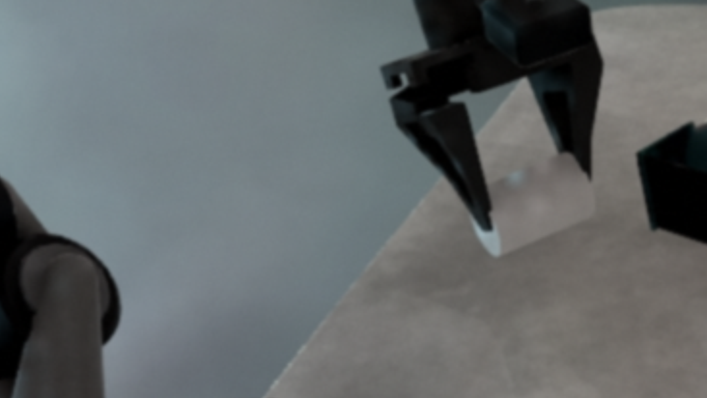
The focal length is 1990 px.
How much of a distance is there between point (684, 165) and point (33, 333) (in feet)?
1.385

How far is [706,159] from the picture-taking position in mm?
1106

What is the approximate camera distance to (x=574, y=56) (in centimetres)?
105.0

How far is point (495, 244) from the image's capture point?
1.073 m

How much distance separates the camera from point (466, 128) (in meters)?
1.038

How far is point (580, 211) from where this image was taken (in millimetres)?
1078

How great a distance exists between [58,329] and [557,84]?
14.23 inches

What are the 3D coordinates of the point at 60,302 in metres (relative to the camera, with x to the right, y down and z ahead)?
(-0.120, 0.042, 0.825)

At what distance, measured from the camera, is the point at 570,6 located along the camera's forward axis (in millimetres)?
971

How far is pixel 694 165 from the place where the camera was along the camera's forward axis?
1.102 m

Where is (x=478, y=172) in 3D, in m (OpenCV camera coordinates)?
(0.066, -0.014, 1.050)

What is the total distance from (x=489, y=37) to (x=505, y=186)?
10.6 centimetres

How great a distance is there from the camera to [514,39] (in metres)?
0.965
